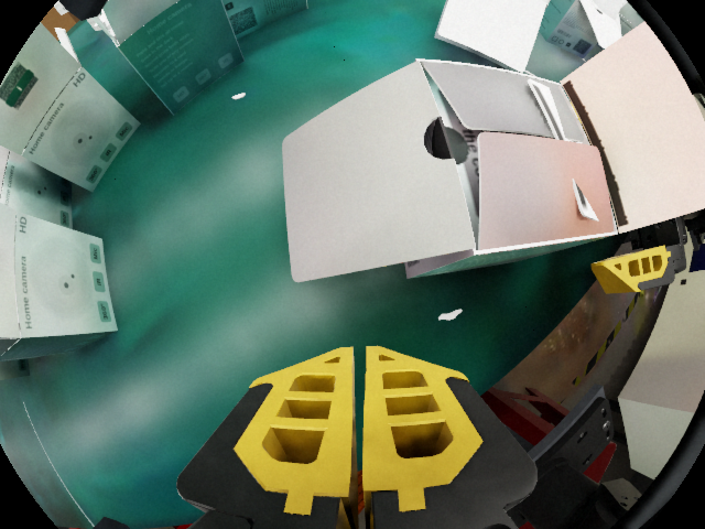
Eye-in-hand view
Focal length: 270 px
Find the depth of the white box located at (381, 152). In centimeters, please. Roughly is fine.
Approximately 10 cm.
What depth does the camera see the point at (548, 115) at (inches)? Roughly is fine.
Approximately 3 in.
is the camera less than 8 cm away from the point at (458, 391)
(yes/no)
Yes.
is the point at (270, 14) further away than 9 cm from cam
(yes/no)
Yes.
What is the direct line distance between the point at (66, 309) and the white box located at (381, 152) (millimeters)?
Approximately 229 mm.
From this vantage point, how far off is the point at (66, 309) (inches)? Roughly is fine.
Approximately 5 in.
